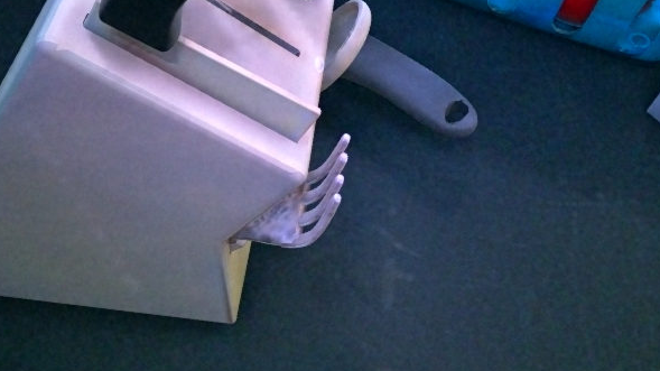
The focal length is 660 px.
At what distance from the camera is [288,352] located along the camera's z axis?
23.7 cm

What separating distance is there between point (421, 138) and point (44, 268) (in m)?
0.164

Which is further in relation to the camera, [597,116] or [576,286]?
[597,116]

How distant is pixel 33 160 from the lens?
15.9 centimetres

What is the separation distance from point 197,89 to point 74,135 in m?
0.031

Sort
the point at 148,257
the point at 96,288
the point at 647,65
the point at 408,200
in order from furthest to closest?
the point at 647,65 → the point at 408,200 → the point at 96,288 → the point at 148,257

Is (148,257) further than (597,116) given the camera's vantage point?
No

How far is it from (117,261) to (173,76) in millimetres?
81

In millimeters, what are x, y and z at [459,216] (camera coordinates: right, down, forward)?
(54, 13, 274)

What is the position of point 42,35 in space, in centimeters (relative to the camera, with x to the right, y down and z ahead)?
(-5.6, -2.9, 12.7)

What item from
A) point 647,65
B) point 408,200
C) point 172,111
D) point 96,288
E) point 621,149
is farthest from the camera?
point 647,65

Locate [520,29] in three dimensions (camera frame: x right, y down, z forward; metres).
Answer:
(0.097, -0.079, 0.338)

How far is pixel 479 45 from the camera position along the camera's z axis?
32.9 cm

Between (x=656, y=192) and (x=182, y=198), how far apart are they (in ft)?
0.713

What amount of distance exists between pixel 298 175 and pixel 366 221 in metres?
0.118

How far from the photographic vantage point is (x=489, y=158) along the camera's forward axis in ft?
0.958

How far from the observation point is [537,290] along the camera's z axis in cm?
25.9

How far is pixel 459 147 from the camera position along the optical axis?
29.4 centimetres

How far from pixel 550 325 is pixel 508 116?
10.1cm

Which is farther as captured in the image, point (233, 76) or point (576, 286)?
point (576, 286)

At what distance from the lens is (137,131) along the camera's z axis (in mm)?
146

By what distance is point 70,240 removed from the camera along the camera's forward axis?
0.192 metres

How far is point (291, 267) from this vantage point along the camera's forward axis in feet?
0.838
